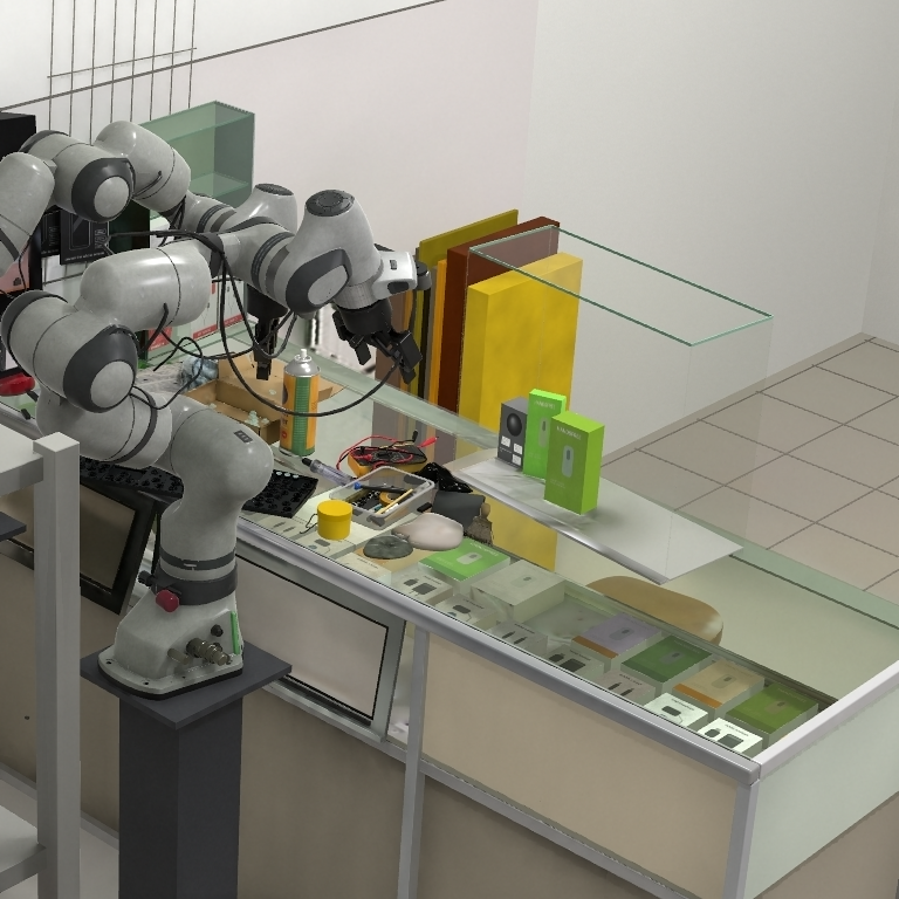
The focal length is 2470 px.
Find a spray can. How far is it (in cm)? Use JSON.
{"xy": [304, 381], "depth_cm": 430.2}
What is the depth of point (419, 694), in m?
3.951
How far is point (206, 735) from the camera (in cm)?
367.0
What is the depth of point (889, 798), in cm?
400.0
